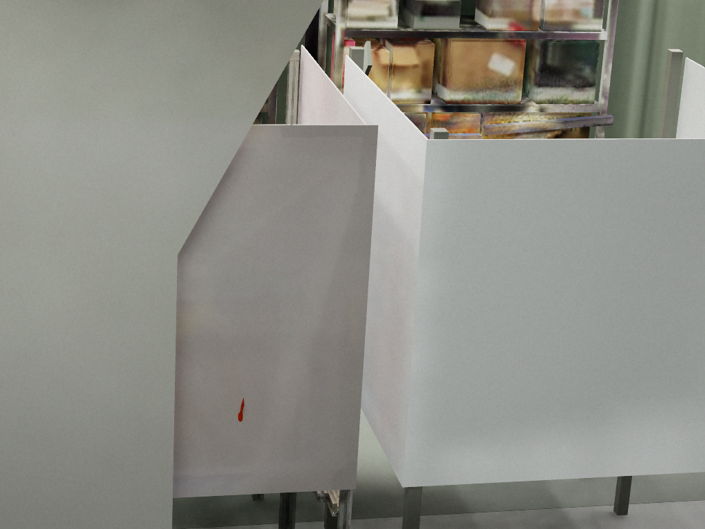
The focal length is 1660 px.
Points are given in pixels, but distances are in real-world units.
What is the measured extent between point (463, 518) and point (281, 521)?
2.604 feet

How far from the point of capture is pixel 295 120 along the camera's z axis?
5.267 metres

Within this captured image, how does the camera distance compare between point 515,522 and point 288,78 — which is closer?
point 288,78

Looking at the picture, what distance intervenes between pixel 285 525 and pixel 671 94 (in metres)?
1.918

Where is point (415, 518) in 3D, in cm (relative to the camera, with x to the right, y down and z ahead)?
(17.7, 71.5, 466.2)

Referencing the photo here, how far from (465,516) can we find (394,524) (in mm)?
270

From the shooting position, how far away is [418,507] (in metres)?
4.654

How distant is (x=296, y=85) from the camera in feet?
17.155

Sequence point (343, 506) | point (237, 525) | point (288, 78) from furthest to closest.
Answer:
point (237, 525) > point (288, 78) > point (343, 506)

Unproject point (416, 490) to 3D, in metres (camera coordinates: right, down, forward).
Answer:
(0.178, 0.631, 4.632)

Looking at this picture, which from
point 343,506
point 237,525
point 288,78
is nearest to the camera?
point 343,506

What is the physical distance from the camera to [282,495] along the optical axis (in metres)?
5.421

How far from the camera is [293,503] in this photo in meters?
5.718

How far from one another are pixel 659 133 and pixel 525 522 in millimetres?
1469

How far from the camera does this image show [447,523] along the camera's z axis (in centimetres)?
588.4

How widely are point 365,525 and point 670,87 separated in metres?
1.847

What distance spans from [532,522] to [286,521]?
979 mm

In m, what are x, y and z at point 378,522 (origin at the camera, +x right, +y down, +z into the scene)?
(0.091, 0.914, 5.866)

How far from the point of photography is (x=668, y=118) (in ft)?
18.135

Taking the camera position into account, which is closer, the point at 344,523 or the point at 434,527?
the point at 344,523

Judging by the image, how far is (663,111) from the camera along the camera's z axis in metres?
5.531

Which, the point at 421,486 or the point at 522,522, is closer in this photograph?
the point at 421,486

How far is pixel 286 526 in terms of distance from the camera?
17.967 feet
